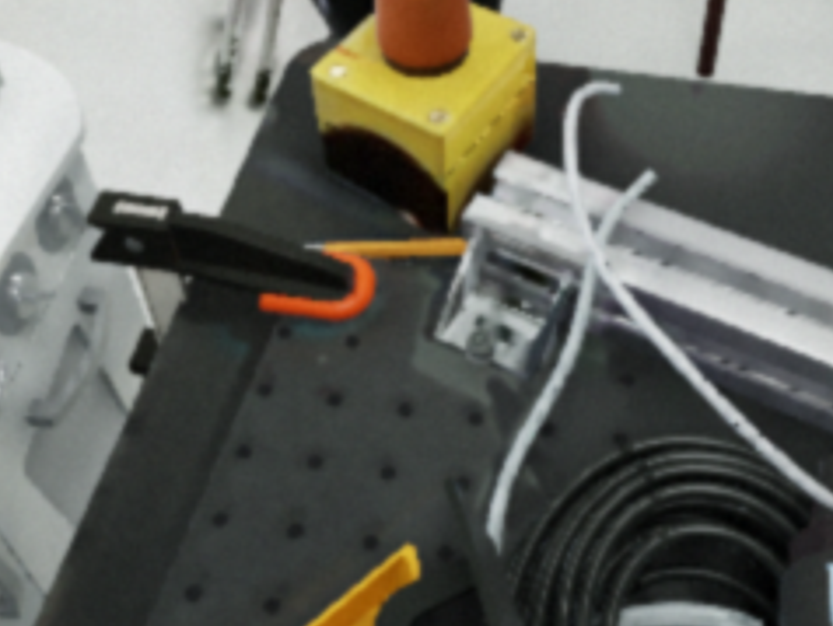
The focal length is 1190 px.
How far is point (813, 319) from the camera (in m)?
0.424
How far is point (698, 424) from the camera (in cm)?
42.6
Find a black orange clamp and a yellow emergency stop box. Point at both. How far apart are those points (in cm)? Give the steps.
Black orange clamp: at (145, 239), depth: about 44.0 cm
Yellow emergency stop box: at (386, 134), depth: about 47.3 cm
Gap in the image plane: about 9.4 cm
Depth gap = 47.3 - 44.0 = 3.3 cm
Total distance = sqrt(gap in the image plane^2 + depth gap^2) = sqrt(9.4^2 + 3.3^2) = 10.0 cm
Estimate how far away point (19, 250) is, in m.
0.854
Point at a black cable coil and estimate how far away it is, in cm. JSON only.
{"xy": [715, 473], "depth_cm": 38.4}
